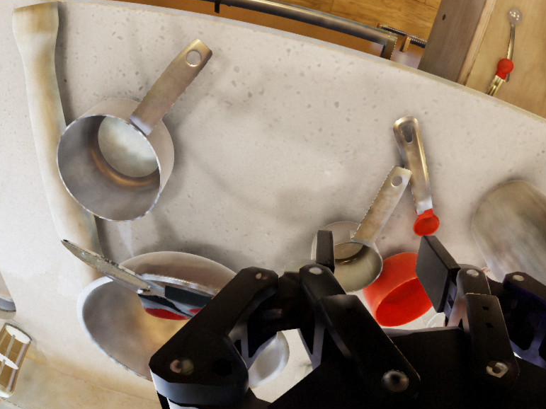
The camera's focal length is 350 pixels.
Which way is the steel measuring cup located at [112, 146] from the fingertips, left or right, and how far? Tell me briefly.

192 millimetres left or so.

Which way is the measuring spoon located at [421, 177] from the fingertips, left or right, and how far? Tell me briefly.

55 millimetres right or so.

Which way is pixel [11, 251] from the fingertips, left or right, and how far? Tell me briefly.

399 millimetres left or so.

Which way is pixel [372, 312] from the fingertips, left or right, and how far? Tell me briefly.

22 millimetres right or so.

Which way is pixel [78, 72] from the fingertips, left or right, and how far? Tell me briefly.

210 millimetres left or so.

Using the camera on the wrist, should the hand be nudged up or down to point right at pixel [78, 72]? Tell me briefly.

Move up in the image.

After going 200 millimetres forward, am I still short of the measuring spoon located at [421, 177]? True or false?

false

